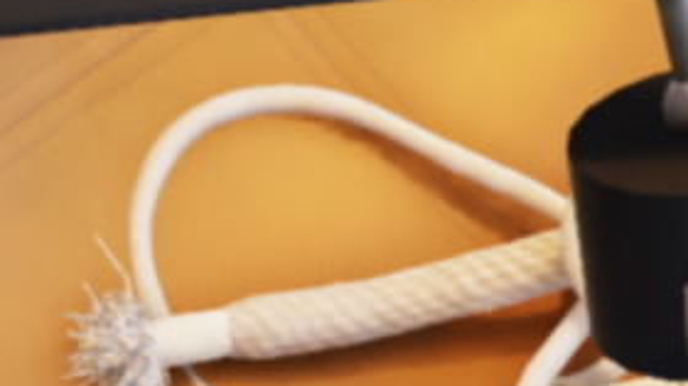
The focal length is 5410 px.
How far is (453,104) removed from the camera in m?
1.28

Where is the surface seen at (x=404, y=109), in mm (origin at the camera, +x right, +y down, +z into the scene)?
(14, -20, 1278)

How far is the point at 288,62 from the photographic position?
1.27 m

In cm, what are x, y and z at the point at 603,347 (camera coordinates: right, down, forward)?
(2.9, 1.7, 60.0)

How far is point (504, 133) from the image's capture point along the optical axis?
1.28m

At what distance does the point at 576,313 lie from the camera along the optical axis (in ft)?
4.00

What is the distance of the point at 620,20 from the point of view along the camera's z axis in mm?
1298

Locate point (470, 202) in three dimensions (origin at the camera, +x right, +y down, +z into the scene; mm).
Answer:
(30, 2, 1269)

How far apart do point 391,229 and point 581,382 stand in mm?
69

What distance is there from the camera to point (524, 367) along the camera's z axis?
4.037ft

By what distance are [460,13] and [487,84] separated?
20 mm

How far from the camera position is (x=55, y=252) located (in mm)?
1233

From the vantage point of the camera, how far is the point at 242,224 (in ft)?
4.11

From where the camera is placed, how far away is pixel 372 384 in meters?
1.23

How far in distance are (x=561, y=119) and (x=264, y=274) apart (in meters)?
0.09

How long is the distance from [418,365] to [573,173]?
2.120 feet
